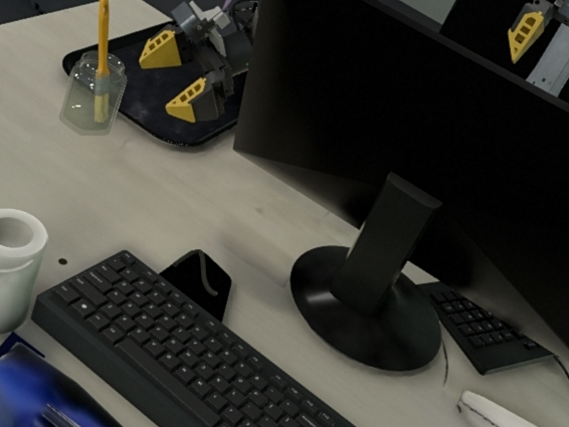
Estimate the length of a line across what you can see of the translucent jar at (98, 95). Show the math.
Real size ≈ 7.0 cm
Edge pixels: (67, 85), (120, 102)
Size in pixels = √((120 − 67)² + (102 − 85)²) = 56 px
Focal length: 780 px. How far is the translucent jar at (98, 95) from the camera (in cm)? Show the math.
Distance = focal length × real size ÷ size in pixels = 780 × 7.0 ÷ 56 = 97.5 cm
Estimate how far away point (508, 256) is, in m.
0.774
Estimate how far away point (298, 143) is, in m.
0.853
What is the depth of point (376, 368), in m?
0.860
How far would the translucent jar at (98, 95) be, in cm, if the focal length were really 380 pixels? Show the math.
Distance = focal length × real size ÷ size in pixels = 380 × 7.0 ÷ 56 = 47.5 cm
